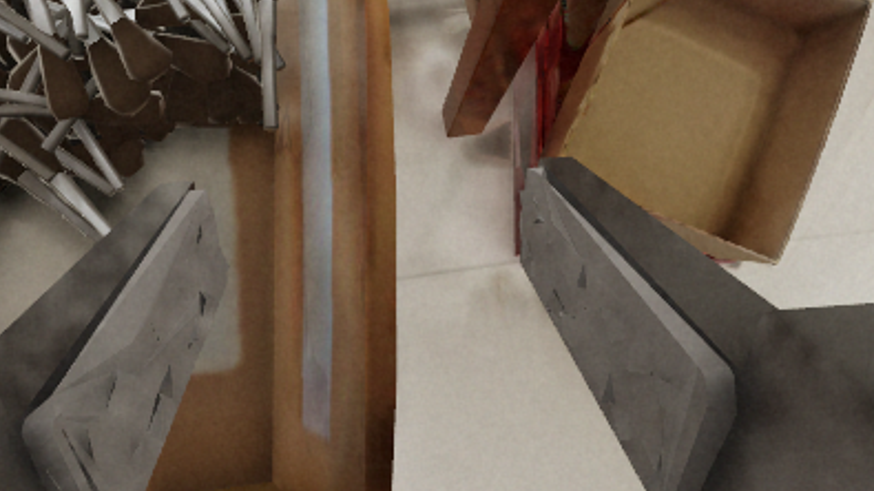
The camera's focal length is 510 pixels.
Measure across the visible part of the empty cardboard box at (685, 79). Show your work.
Real size ~ 26.5 cm
Edges: (590, 37), (824, 141)
Size in the image = sqrt((824 - 590)**2 + (141 - 37)**2) = 256 px
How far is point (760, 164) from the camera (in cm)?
59.6
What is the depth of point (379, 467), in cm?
5.9
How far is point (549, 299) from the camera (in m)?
0.059
